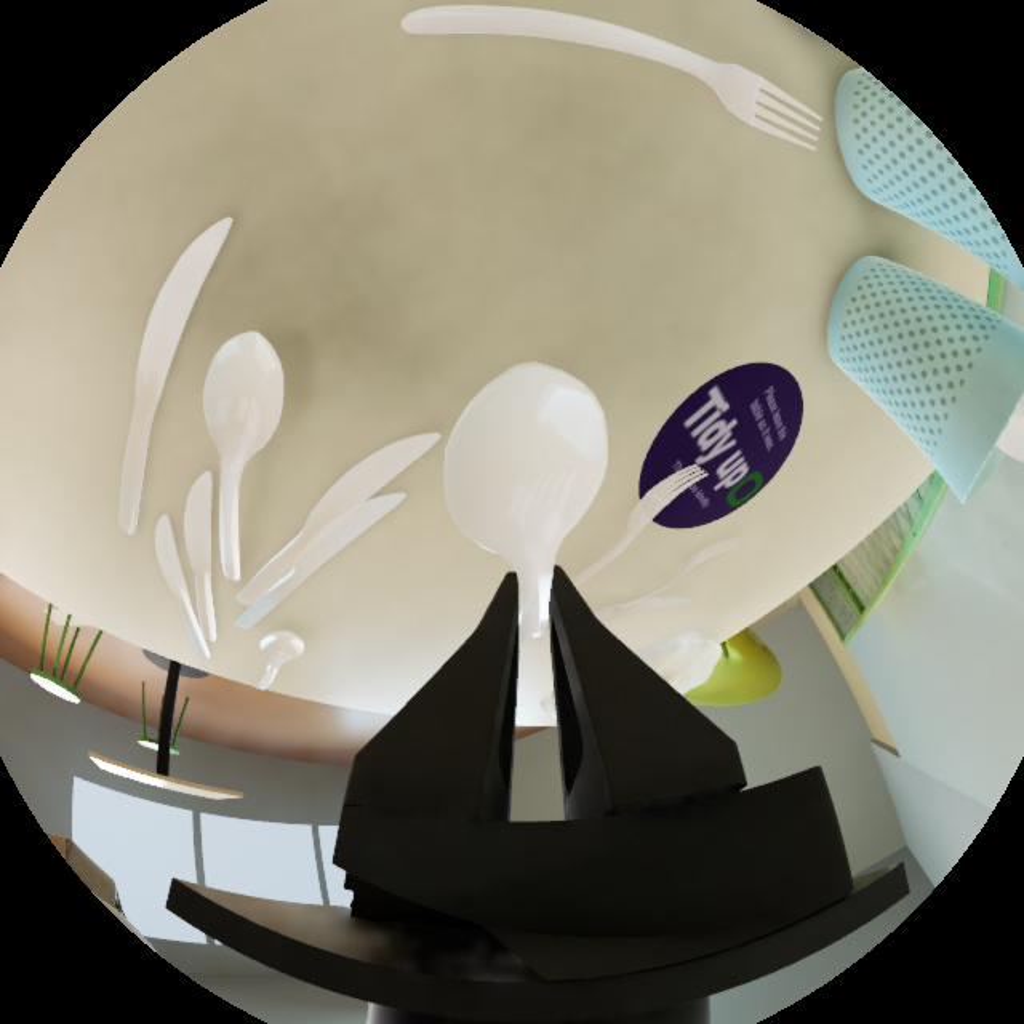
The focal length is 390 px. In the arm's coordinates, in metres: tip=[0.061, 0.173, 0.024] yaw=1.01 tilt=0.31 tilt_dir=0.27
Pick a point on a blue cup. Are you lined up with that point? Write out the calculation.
Blue cup: at (876, 325)
Spot straight below the gripper: (491, 449)
Offset right in the image ≈ 0.176 m
Offset up in the image ≈ 0.072 m
Image right, in the arm's axes = (cos(yaw), sin(yaw)) = (cos(1.01), sin(1.01)) = (0.532, 0.847)
Image up, in the arm's axes = (-sin(yaw), cos(yaw)) = (-0.847, 0.532)
Move = offset right × image right + offset up × image up = 0.176 × (0.532, 0.847) + 0.072 × (-0.847, 0.532) = (0.033, 0.187) m
New position = tip + move = (0.061, 0.173) + (0.033, 0.187) = (0.094, 0.360) m
Length of the move = √(0.033² + 0.187²) = 0.190 m
Lined up (within 0.02 m)? 0.190 ≥ 0.02, so no
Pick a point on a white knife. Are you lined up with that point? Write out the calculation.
White knife: at (312, 560)
Spot straight below the gripper: (491, 449)
Offset right in the image ≈ -0.099 m
Offset up in the image ≈ -0.046 m
Image right, in the arm's axes = (cos(yaw), sin(yaw)) = (cos(1.01), sin(1.01)) = (0.532, 0.847)
Image up, in the arm's axes = (-sin(yaw), cos(yaw)) = (-0.847, 0.532)
Move = offset right × image right + offset up × image up = -0.099 × (0.532, 0.847) + (-0.046) × (-0.847, 0.532) = (-0.014, -0.108) m
New position = tip + move = (0.061, 0.173) + (-0.014, -0.108) = (0.047, 0.065) m
Length of the move = √((-0.014)² + (-0.108)²) = 0.109 m
Lined up (within 0.02 m)? 0.109 ≥ 0.02, so no
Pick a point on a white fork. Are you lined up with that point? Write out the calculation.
White fork: at (637, 522)
Spot straight below the gripper: (491, 449)
Offset right in the image ≈ 0.078 m
Offset up in the image ≈ -0.064 m
Image right, in the arm's axes = (cos(yaw), sin(yaw)) = (cos(1.01), sin(1.01)) = (0.532, 0.847)
Image up, in the arm's axes = (-sin(yaw), cos(yaw)) = (-0.847, 0.532)
Move = offset right × image right + offset up × image up = 0.078 × (0.532, 0.847) + (-0.064) × (-0.847, 0.532) = (0.096, 0.032) m
New position = tip + move = (0.061, 0.173) + (0.096, 0.032) = (0.157, 0.205) m
Length of the move = √(0.096² + 0.032²) = 0.101 m
Lined up (within 0.02 m)? 0.101 ≥ 0.02, so no
